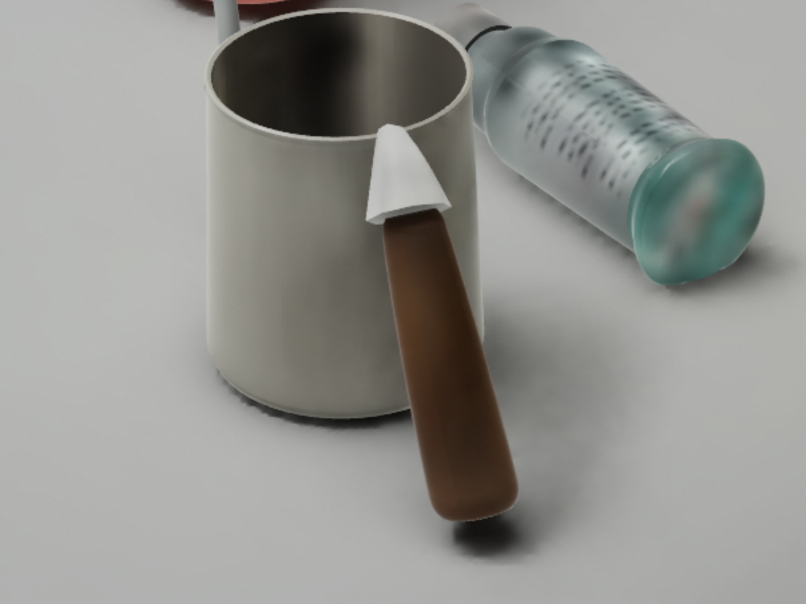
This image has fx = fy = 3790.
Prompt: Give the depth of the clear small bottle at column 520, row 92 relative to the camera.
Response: It's roughly 1131 millimeters from the lens.

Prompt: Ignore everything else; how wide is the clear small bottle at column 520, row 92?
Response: 43 millimeters wide.

